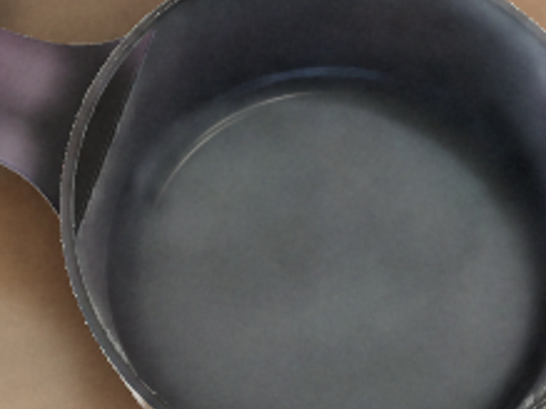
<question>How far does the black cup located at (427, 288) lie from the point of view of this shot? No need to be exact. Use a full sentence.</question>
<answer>The black cup located at (427, 288) lies at roughly 0.63 m from the camera.</answer>
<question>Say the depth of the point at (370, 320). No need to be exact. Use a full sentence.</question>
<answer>From the lens, the point at (370, 320) is about 0.63 m away.</answer>
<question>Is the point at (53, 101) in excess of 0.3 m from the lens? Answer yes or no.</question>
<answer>Yes</answer>
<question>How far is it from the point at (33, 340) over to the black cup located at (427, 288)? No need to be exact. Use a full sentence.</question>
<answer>The Euclidean distance from the point at (33, 340) to the black cup located at (427, 288) measures 0.06 m.</answer>
